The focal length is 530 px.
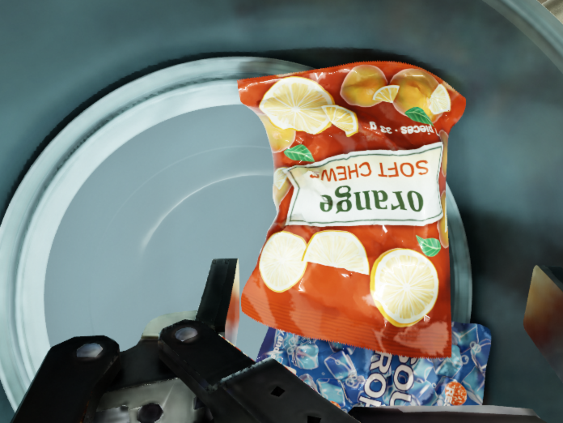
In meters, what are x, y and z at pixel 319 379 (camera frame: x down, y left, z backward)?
(0.078, -0.017, -0.246)

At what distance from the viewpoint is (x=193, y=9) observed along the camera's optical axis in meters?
0.22

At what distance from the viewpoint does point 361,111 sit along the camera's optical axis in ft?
0.73

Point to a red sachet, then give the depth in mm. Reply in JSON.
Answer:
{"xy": [367, 181], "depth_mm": 231}

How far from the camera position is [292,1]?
0.21m

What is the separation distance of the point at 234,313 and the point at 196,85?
136 mm

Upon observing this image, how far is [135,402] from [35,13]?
0.14 metres

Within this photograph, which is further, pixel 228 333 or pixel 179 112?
pixel 179 112

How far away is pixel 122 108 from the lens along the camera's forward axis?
9.47 inches

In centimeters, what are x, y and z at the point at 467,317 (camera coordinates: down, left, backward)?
(5.2, -9.1, -26.0)

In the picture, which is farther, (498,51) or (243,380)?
(498,51)

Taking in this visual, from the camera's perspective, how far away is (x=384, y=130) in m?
0.22

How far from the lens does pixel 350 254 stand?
9.20 inches

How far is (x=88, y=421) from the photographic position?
0.299ft

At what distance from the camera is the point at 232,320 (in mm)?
134

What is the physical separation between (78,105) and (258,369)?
181 millimetres

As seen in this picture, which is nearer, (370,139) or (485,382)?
(370,139)

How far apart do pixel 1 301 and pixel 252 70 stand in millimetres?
151
